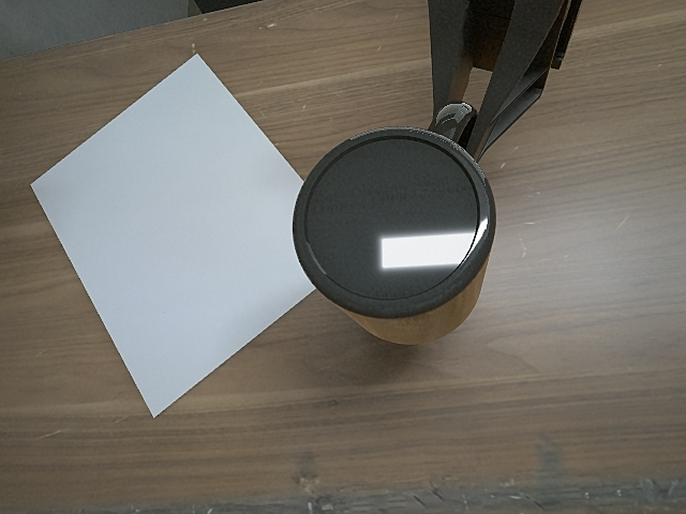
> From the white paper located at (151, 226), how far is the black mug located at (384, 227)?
It's about 29.6 cm.
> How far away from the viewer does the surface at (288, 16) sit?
About 46.5 cm.
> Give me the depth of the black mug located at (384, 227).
I'd estimate 20.3 cm.
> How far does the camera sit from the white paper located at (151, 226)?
Estimated at 42.6 cm.
